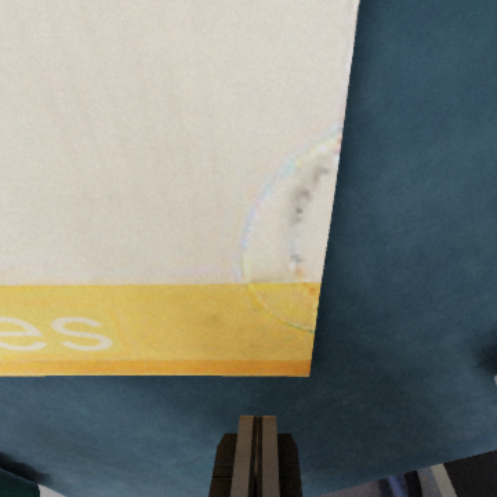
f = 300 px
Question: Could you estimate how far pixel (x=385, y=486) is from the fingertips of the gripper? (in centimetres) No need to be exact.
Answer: roughly 35cm

